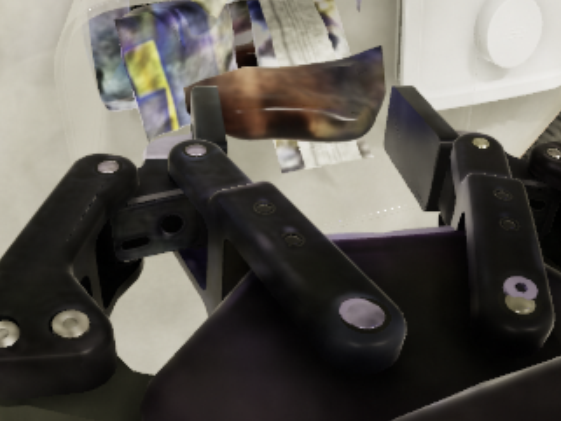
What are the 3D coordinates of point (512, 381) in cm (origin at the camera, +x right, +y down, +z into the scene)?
(2.0, 1.5, 4.6)

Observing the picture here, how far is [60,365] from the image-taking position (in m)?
0.072

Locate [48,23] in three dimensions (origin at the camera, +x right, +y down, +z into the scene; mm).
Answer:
(-131, -103, 292)

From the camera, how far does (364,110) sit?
16.7 centimetres

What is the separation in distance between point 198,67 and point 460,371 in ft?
0.693

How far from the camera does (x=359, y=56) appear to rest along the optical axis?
0.597 feet

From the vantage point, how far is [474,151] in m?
0.127

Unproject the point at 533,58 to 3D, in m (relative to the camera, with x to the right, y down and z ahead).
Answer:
(0.185, -0.102, 0.379)

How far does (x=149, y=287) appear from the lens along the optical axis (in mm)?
420

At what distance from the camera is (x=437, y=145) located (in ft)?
0.454

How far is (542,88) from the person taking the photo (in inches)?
15.46

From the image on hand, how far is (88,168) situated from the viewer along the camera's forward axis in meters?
0.110

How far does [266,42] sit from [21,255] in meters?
0.215

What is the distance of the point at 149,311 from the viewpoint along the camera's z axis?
434 millimetres
